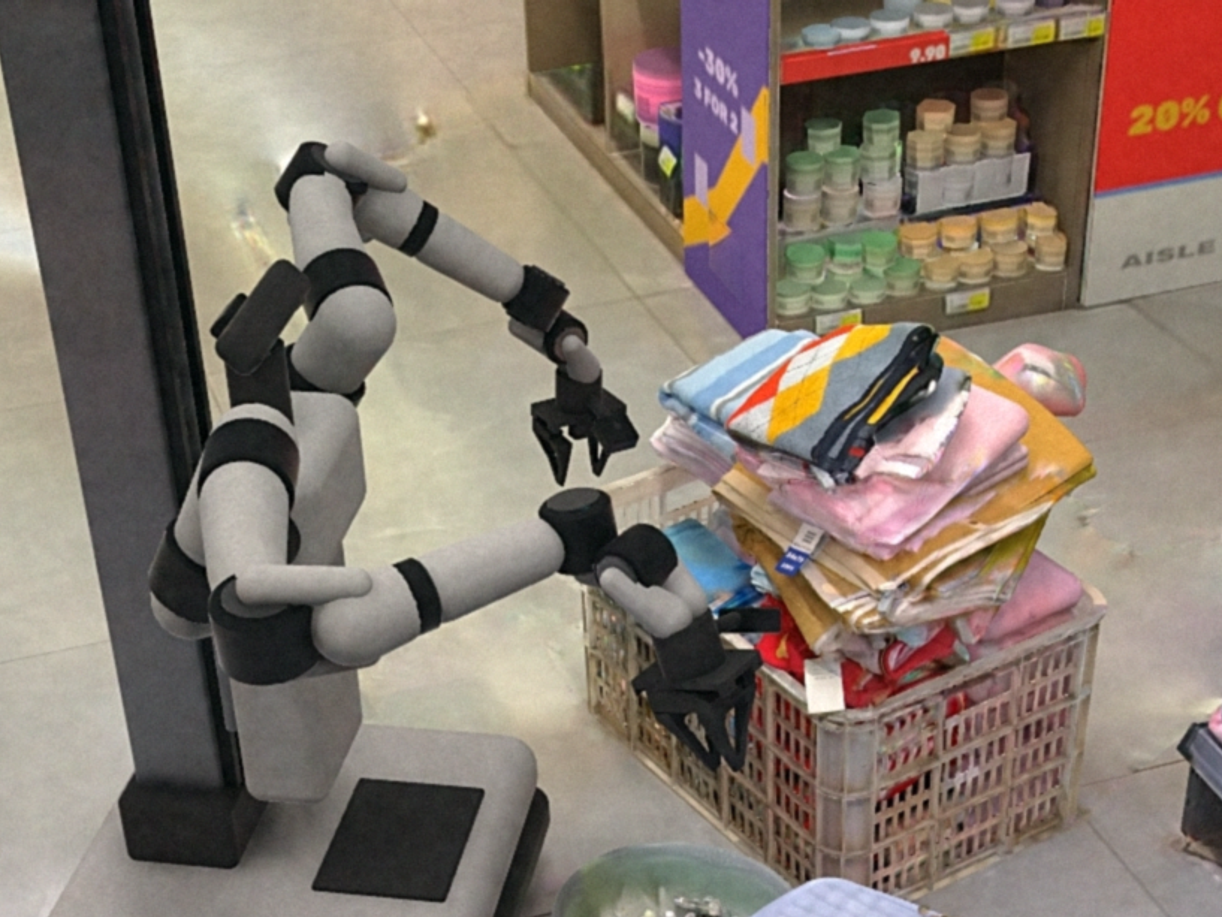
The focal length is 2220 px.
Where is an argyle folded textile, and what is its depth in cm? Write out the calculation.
Location: (847, 386)
Opposite edges: (738, 407), (967, 401)
Size in the image = √((967 − 738)² + (407 − 401)²) = 229 px
True size ≈ 24.5 cm
Distance from the camera = focal length × true size / size in the image = 2220 × 24.5 / 229 = 237.5 cm
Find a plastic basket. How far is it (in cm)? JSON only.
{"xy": [836, 784], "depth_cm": 250.8}
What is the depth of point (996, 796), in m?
2.682
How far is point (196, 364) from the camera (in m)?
2.202
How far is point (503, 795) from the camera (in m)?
2.544
